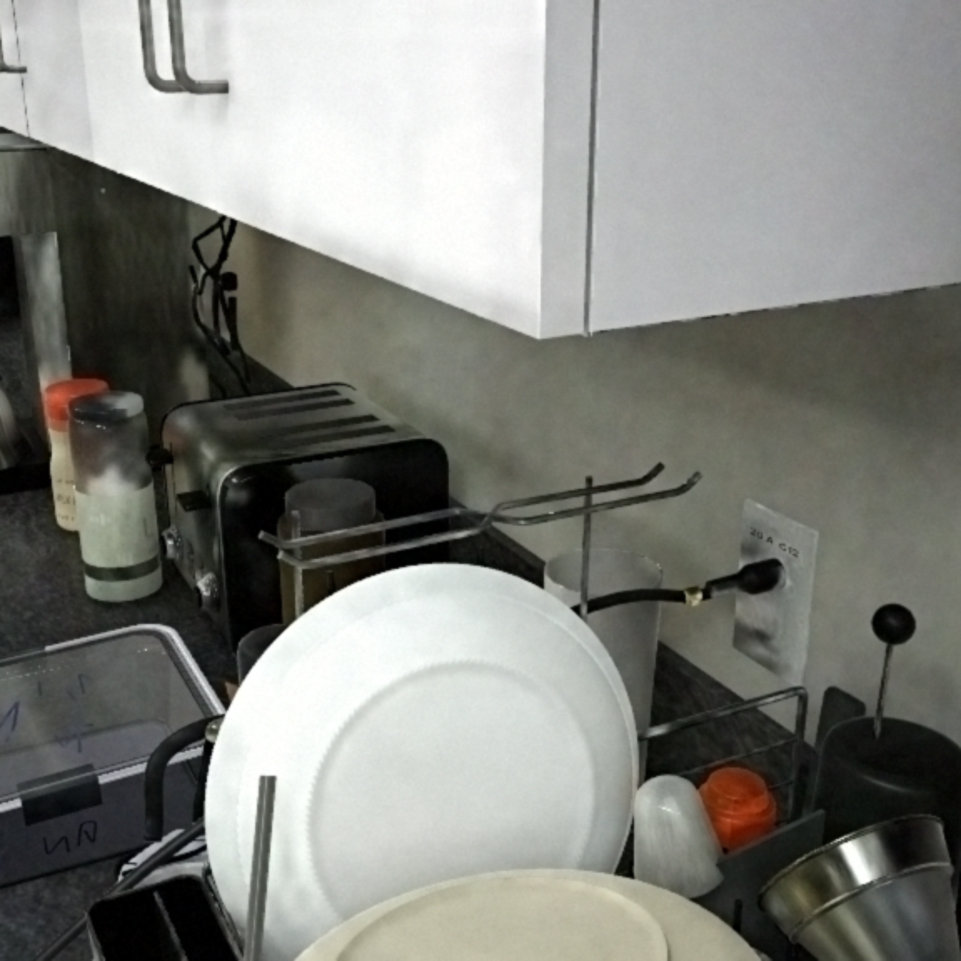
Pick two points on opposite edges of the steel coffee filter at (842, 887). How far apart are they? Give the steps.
Real size ≈ 7.7 cm
Edges: (762, 887), (950, 887)
Size in the image = 950 - 762 = 188 px
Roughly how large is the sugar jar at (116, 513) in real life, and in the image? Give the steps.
Real size ≈ 22.2 cm
Edges: (103, 392), (126, 602)
Size in the image = √((126 - 103)² + (602 - 392)²) = 211 px
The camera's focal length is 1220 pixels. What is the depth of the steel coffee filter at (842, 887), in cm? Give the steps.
Depth = focal length · real size / size in the image = 1220 · 7.7 / 188 = 50.0 cm
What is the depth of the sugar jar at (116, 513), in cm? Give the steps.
Depth = focal length · real size / size in the image = 1220 · 22.2 / 211 = 128.4 cm
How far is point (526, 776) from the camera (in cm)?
60.9
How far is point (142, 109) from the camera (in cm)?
92.0
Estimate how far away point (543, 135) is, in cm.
40.7
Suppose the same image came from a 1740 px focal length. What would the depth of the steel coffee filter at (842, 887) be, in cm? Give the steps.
Depth = focal length · real size / size in the image = 1740 · 7.7 / 188 = 71.3 cm
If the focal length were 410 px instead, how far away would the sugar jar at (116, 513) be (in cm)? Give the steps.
Depth = focal length · real size / size in the image = 410 · 22.2 / 211 = 43.1 cm
